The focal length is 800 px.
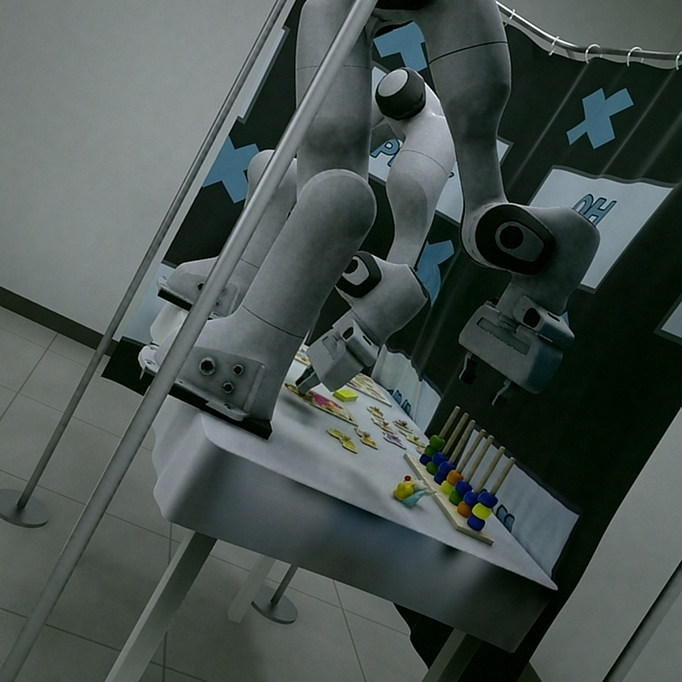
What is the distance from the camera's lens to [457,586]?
117.7 cm

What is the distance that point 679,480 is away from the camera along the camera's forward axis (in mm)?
2487

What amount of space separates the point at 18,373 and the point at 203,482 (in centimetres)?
217.3

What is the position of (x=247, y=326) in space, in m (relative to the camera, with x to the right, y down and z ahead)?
(-0.136, -0.021, 1.165)

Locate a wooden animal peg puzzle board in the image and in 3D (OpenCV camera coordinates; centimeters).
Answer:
[356, 383], at (3.9, 10.4, 195.6)

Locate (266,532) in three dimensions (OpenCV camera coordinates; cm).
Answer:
(-10.1, 25.8, 108.0)

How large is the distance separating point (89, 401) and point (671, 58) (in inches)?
91.12

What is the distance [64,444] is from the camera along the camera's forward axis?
2.605 metres

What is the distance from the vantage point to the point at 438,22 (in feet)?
3.530

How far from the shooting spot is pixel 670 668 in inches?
86.54

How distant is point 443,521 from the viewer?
1256mm

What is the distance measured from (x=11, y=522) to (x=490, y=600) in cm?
134.8

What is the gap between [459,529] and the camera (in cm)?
124.7

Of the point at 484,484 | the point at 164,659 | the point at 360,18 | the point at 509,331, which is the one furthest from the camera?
the point at 164,659

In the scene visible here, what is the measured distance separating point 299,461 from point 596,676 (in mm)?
1732

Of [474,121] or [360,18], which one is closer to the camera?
[360,18]

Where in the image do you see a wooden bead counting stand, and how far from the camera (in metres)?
(459, 526), 1.245 metres

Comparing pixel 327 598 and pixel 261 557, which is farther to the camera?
pixel 327 598

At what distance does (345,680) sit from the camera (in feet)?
7.095
